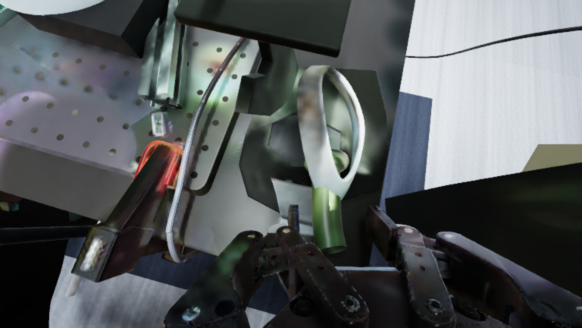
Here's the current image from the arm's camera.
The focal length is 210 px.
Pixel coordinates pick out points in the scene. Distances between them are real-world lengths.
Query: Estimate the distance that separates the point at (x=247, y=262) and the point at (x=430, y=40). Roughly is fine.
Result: 1.66 metres
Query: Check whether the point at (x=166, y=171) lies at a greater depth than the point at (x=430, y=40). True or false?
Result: false
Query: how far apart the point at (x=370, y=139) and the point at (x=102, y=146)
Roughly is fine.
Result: 0.24 metres
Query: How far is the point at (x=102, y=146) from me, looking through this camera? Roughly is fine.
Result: 0.19 metres
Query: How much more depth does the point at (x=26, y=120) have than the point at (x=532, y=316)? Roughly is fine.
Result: 0.13 metres
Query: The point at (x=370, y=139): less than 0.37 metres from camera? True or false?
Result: true
